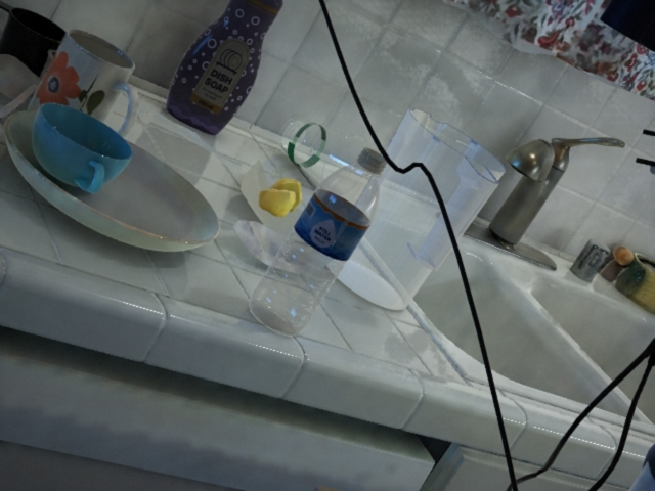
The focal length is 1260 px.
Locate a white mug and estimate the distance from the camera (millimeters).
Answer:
[94,74], 1337 millimeters

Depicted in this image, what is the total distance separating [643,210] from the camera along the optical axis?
2.213m

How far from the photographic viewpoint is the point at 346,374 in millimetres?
1241

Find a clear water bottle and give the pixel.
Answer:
(312, 233)

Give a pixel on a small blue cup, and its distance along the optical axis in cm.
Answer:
(93,145), 129.2 cm

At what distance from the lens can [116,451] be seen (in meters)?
1.177

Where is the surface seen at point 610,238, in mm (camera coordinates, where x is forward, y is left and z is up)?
(2217, -499, 12)

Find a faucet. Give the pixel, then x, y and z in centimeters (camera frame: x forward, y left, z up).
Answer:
[513, 214], at (198.6, -29.3, 4.9)

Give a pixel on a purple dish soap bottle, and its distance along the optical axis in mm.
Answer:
(228, 65), 1646 mm

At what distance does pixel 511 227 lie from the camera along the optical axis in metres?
1.995

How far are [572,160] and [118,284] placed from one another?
1144 millimetres

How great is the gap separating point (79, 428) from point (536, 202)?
1.023 meters

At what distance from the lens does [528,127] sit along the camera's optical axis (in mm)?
2009

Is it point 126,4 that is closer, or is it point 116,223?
point 116,223

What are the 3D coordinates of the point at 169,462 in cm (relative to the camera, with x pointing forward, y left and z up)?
(121.1, 15.2, -20.9)

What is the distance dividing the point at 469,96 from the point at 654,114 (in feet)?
1.217

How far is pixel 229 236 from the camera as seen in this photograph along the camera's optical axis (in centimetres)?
138.5

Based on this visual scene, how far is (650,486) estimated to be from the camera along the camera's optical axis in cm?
110.8

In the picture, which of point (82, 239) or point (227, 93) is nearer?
point (82, 239)

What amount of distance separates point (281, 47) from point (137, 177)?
475 millimetres

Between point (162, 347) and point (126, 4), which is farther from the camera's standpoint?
point (126, 4)

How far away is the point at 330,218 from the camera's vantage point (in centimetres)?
117.6
